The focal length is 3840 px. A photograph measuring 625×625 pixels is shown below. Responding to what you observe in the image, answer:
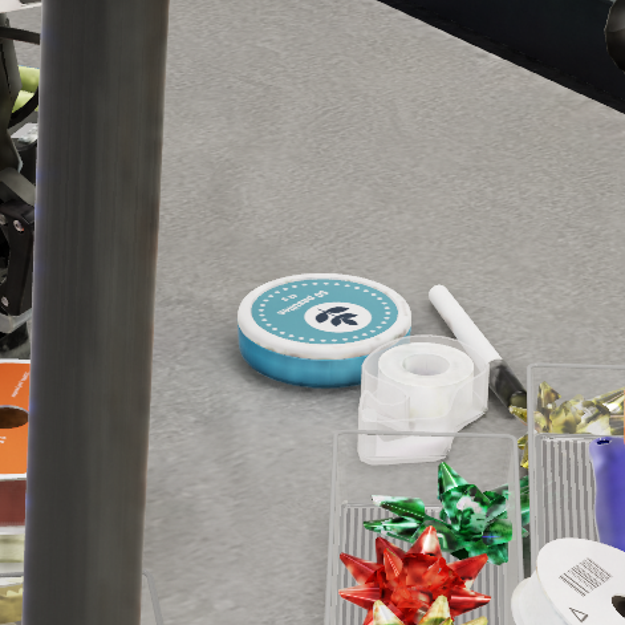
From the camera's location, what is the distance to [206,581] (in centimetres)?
155.9

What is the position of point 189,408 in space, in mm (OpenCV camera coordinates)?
(-54, 42, 1693)

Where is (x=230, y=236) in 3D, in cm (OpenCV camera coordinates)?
(-3.9, -3.6, 184.9)

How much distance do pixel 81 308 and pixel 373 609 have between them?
70.8 centimetres

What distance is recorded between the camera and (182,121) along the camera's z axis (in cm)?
197.0

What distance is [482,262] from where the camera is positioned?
1.829 meters

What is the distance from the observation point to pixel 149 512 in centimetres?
160.9

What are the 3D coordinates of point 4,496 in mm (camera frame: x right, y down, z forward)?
(-120, 72, 1502)

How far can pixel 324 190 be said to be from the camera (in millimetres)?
1899

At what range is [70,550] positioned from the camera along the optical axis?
822 mm

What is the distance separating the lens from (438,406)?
167.5 cm

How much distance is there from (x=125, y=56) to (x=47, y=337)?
0.066 metres

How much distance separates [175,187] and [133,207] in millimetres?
1106

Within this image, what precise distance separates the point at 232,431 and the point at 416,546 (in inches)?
6.27

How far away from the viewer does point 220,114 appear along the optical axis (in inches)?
77.90

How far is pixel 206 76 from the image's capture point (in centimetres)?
202.3
